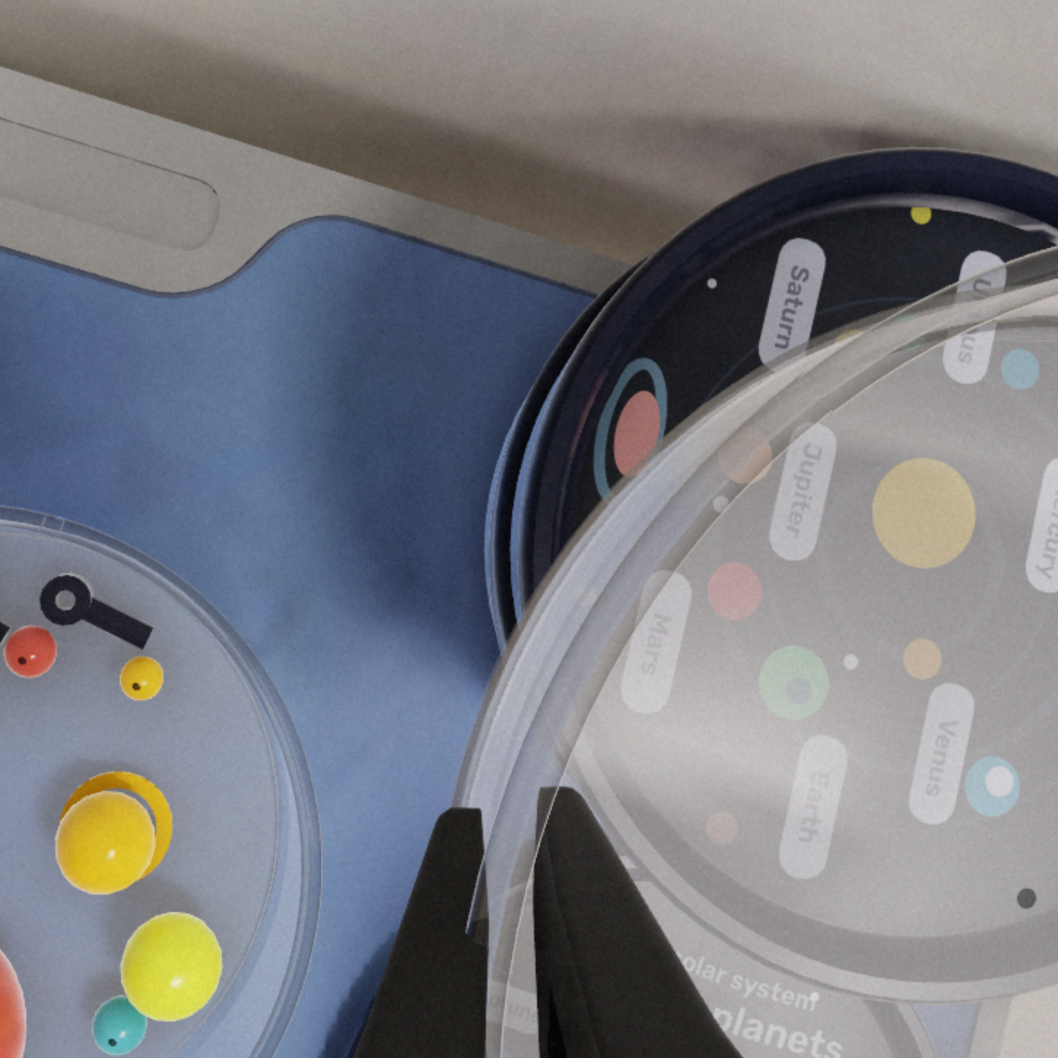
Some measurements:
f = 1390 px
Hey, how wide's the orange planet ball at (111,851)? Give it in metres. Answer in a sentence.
The span of the orange planet ball at (111,851) from edge to edge is 0.017 m.
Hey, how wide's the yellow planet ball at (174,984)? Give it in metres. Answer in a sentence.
The span of the yellow planet ball at (174,984) from edge to edge is 0.018 m.
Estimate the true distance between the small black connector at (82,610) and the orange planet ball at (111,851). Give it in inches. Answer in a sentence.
The direct distance between the small black connector at (82,610) and the orange planet ball at (111,851) works out to 1.7 in.
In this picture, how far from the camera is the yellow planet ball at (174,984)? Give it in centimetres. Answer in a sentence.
The yellow planet ball at (174,984) sits 24.5 cm from the camera.
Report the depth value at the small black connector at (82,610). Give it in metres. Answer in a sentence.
Seen from the camera, the small black connector at (82,610) lies at a depth of 0.260 m.
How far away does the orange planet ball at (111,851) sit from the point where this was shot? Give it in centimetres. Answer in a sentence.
The orange planet ball at (111,851) appears at a camera distance of 24.6 cm.
